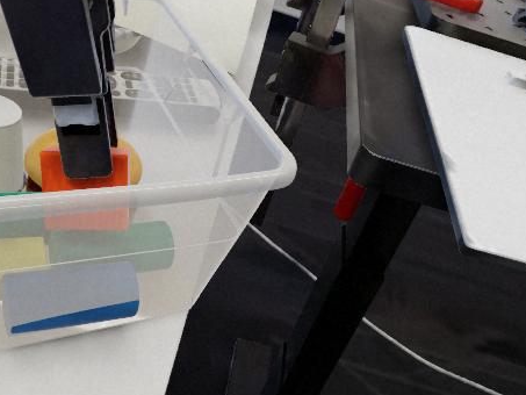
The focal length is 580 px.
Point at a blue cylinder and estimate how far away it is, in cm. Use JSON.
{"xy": [57, 322], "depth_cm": 27.6}
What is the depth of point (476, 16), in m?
0.367
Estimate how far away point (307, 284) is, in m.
1.485
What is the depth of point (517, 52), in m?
0.348
